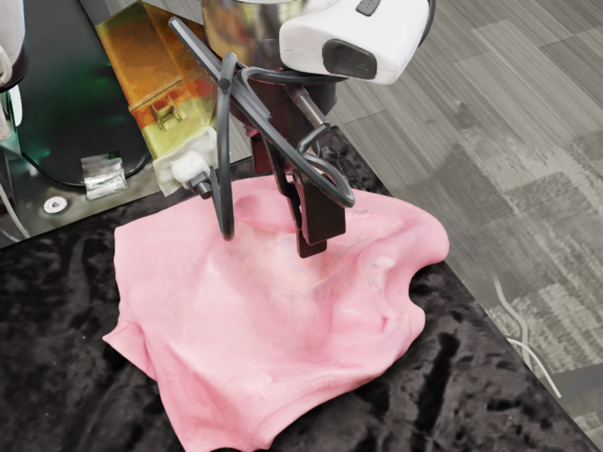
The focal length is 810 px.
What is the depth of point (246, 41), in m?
0.452
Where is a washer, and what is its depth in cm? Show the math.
Location: (50, 210)
Endpoints: (44, 205), (66, 205)
Span in the image = 66 - 44 = 22 px
Actual span ≈ 2.2 cm
Depth = focal length · actual span / span in the image = 810 · 2.2 / 22 = 81.0 cm
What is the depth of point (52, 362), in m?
0.617
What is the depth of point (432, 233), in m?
0.645
